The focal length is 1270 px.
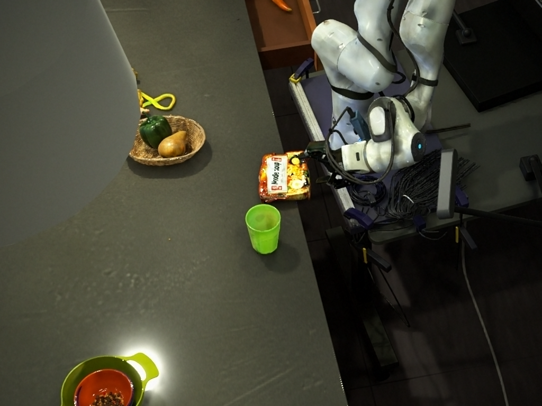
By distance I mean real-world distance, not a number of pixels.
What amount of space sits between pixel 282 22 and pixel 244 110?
1.690 ft

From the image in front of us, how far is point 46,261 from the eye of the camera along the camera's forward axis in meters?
3.229

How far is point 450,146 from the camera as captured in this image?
355.3cm

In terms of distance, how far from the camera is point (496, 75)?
3659 millimetres

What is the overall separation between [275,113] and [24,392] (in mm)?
2034

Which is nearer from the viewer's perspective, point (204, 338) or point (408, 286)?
point (204, 338)

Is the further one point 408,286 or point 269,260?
point 408,286

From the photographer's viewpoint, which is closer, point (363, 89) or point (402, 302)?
point (363, 89)

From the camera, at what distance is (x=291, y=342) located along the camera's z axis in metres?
3.042

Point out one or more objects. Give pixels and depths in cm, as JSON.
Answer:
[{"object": "light green cup", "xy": [255, 218], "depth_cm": 319.6}, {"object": "beans", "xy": [102, 398], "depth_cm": 292.9}, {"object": "dark green bell pepper", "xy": [162, 129], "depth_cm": 338.6}]

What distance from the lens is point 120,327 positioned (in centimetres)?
309.2

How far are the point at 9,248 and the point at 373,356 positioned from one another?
1343 mm

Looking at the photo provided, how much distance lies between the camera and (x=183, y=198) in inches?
131.52

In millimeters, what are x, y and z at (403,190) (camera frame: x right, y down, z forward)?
(357, -35, 3421)

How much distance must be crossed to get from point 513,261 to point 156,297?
158.8 cm

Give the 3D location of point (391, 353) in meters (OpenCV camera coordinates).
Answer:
(0.376, 0.472, 3.968)

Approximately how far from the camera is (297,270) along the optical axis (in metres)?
3.176

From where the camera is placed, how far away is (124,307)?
312.8cm
